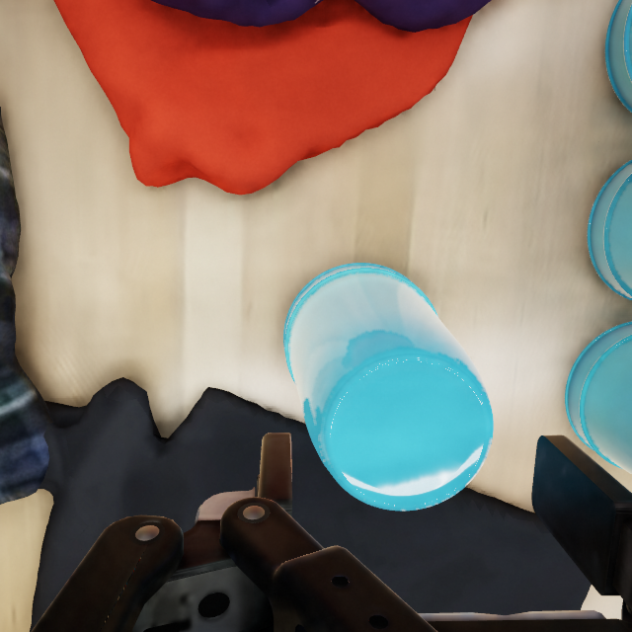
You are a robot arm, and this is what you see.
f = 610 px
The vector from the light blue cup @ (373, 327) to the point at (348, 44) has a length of 13 cm.
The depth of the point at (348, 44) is 25 cm.
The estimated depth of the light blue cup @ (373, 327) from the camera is 19 cm.
